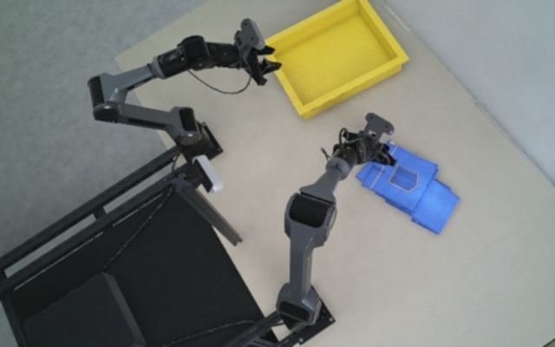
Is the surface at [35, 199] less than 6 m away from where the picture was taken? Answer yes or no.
Yes.
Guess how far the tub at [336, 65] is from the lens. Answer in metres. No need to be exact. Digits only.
1.7
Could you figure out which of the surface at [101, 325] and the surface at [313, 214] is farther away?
surface at [101, 325]
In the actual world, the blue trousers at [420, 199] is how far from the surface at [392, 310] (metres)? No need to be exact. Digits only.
0.3
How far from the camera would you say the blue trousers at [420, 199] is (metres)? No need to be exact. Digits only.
1.5
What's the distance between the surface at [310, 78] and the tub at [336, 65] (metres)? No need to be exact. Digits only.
0.1
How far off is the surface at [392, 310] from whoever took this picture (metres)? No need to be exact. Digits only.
1.4
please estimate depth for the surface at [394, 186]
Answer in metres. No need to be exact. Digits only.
1.5
